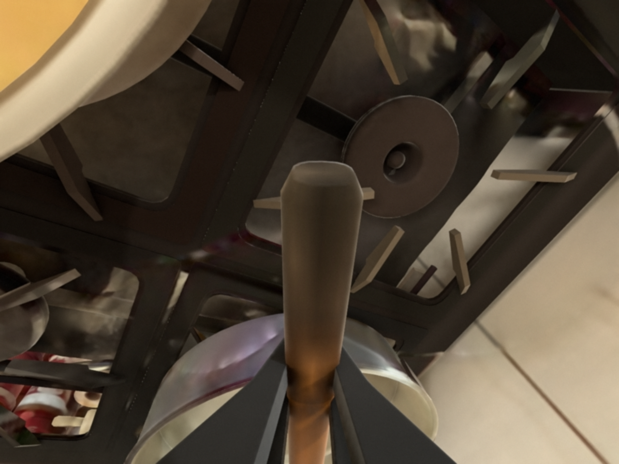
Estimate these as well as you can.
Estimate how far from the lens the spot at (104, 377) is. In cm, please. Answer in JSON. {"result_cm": 28.9}
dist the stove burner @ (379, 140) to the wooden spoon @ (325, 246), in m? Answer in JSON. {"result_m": 0.227}
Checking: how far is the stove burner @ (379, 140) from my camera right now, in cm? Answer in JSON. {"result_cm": 25.6}
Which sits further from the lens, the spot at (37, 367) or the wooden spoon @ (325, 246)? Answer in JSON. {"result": "spot at (37, 367)"}
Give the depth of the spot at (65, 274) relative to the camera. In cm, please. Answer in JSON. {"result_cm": 22.9}
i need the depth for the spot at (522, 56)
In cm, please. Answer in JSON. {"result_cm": 20.9}
